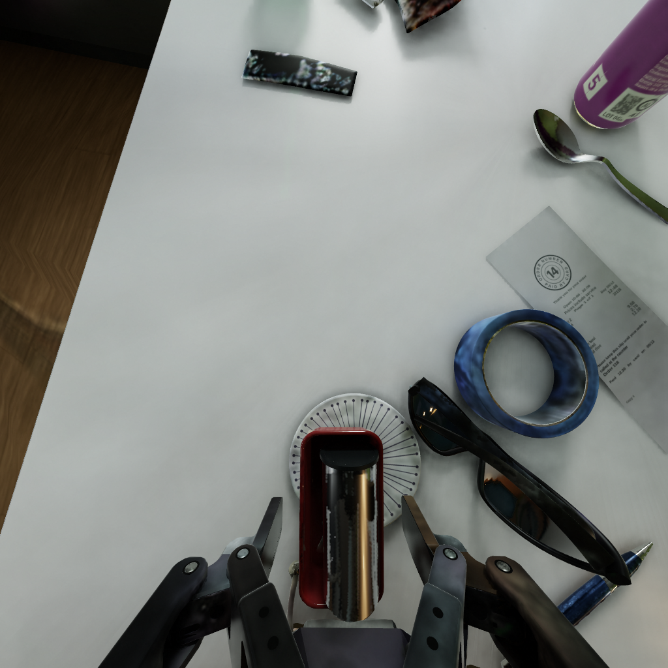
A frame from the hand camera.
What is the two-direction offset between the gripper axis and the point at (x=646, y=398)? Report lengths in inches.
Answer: right 10.1 / up 2.3
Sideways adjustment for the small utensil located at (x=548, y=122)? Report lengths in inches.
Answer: right 7.7
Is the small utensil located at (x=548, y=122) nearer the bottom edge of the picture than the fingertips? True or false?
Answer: false
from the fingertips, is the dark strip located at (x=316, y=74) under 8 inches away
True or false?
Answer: false
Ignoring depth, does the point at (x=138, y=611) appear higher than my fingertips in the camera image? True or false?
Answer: false
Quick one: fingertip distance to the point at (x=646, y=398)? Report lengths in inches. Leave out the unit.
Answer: 10.4
